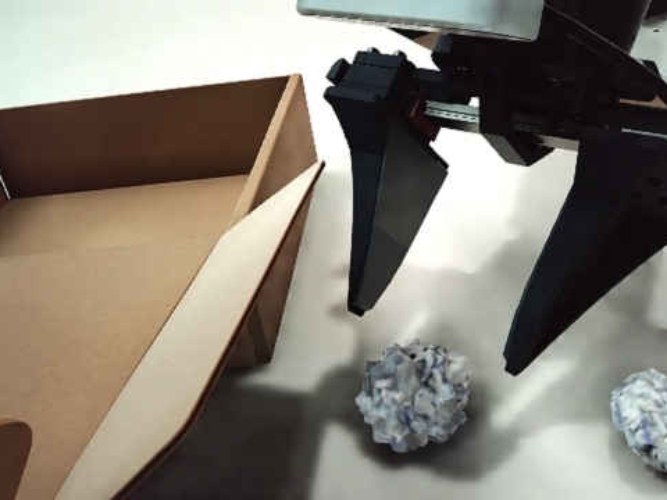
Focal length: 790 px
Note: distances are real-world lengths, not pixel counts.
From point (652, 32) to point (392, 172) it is 42.0 centimeters.
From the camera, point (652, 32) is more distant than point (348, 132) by 31.6 centimeters.
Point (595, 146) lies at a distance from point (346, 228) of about 19.3 centimeters.
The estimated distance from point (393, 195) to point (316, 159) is 17.6 centimeters.
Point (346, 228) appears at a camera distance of 41.0 centimeters.
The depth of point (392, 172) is 29.8 centimeters.
